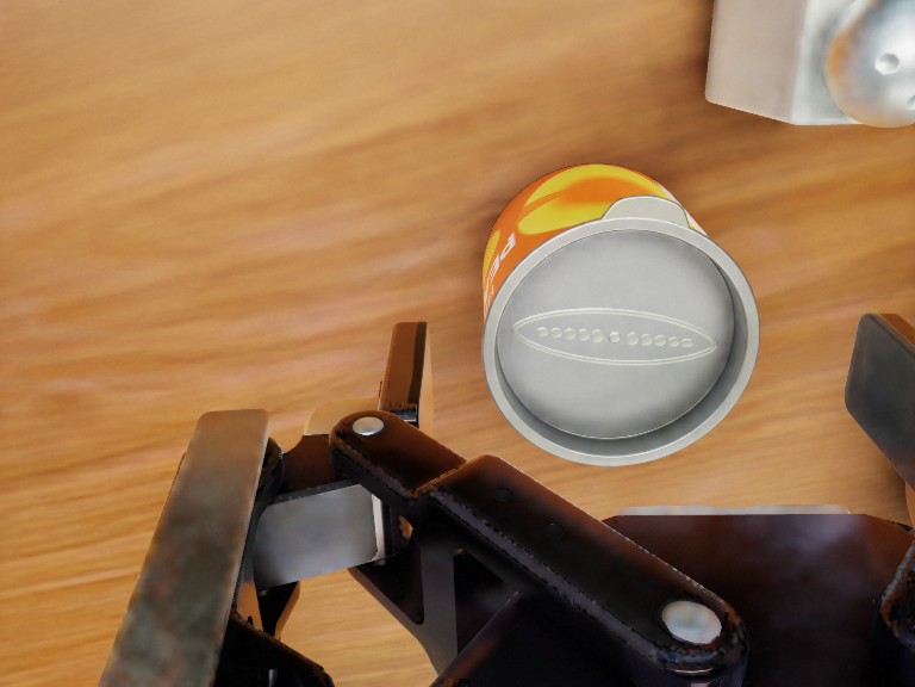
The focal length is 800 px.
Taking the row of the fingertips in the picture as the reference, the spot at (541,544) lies below it.
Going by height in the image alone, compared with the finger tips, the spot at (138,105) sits higher.
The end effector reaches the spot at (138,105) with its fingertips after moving 12.8 centimeters to the left, 3.6 centimeters up and 7.0 centimeters forward.
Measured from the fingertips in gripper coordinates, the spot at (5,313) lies 18.1 centimeters to the left, 2.7 centimeters down and 6.9 centimeters forward.
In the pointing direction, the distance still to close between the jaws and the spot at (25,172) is 7.0 centimeters.
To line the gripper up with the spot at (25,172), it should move 16.4 centimeters to the left and 1.7 centimeters up.
